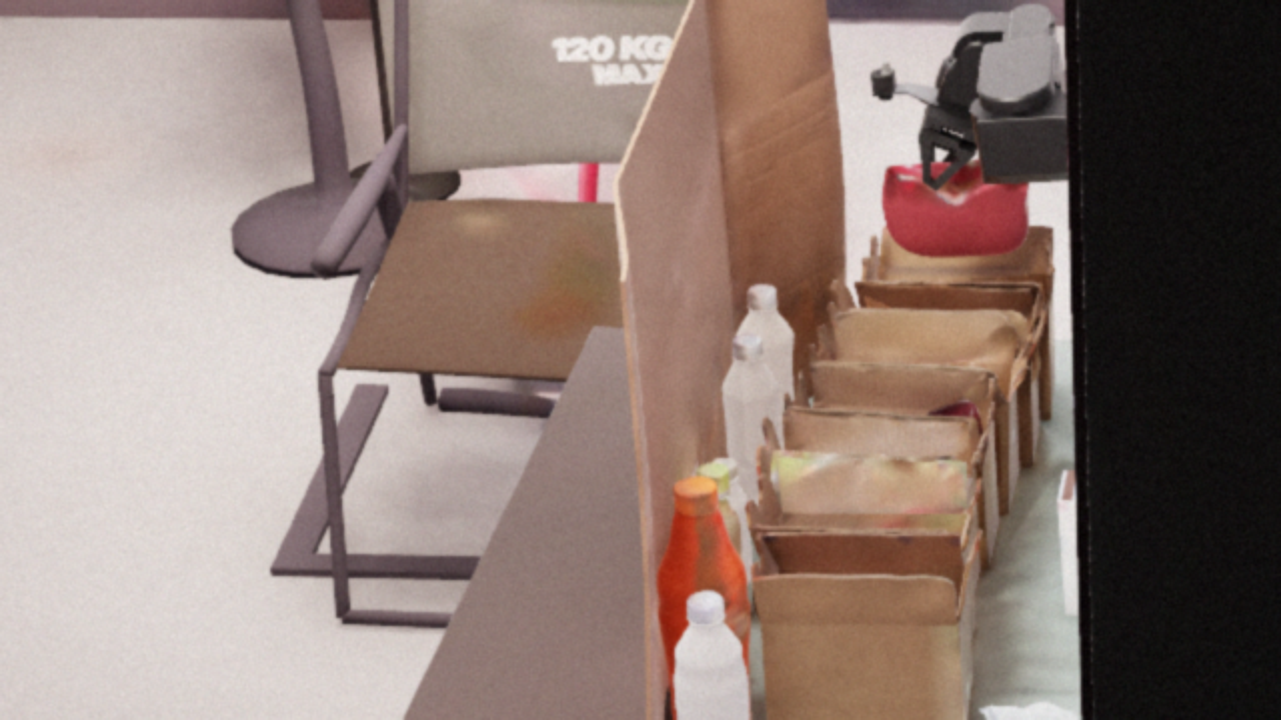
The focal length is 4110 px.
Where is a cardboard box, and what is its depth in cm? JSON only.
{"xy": [833, 631], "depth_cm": 421.0}
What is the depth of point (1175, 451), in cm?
279.6
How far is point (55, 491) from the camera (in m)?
5.950
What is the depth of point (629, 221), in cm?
415.3
